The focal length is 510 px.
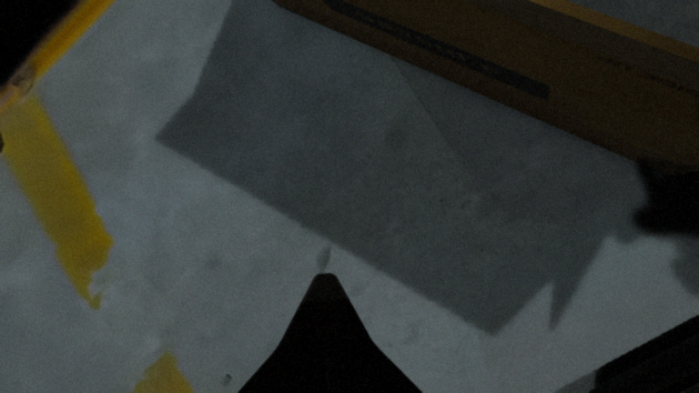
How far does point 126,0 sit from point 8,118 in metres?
0.30

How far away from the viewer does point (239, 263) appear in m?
0.73

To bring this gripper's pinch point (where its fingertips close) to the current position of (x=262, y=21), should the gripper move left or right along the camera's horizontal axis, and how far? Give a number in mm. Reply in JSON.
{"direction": "left", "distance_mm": 118}

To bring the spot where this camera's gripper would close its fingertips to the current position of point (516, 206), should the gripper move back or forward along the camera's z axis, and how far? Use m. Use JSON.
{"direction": "forward", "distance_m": 0.492}

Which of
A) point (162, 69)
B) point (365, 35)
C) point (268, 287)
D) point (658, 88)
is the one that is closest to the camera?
point (658, 88)

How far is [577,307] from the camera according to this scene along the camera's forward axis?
58.6 cm

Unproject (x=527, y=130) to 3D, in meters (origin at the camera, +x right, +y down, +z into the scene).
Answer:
(0.211, -0.078, 0.606)

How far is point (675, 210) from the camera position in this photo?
0.56 meters

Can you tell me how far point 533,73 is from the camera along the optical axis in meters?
0.40

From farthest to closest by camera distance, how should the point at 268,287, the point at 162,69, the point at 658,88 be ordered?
1. the point at 162,69
2. the point at 268,287
3. the point at 658,88

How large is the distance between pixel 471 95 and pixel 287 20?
278mm

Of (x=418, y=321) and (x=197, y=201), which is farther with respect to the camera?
(x=197, y=201)

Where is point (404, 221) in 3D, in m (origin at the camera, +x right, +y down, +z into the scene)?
(0.070, 0.032, 0.653)

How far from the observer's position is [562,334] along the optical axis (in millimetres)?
591

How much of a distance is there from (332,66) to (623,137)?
36.8 cm

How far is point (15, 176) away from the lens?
87.4 cm

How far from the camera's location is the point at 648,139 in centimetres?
43.4

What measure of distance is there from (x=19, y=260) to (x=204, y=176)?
1.289 feet

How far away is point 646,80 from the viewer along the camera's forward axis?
0.29 meters

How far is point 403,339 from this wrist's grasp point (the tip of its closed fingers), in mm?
564

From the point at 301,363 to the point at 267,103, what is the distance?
0.67 meters

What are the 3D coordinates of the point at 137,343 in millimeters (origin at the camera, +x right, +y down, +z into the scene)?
(-326, 227, 788)

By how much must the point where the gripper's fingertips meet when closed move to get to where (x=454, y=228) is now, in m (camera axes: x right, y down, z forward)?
(0.135, 0.018, 0.516)

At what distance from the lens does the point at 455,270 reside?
0.63 metres

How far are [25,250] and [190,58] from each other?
0.45 meters

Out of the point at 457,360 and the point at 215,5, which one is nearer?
the point at 457,360

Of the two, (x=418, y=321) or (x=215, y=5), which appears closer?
(x=418, y=321)
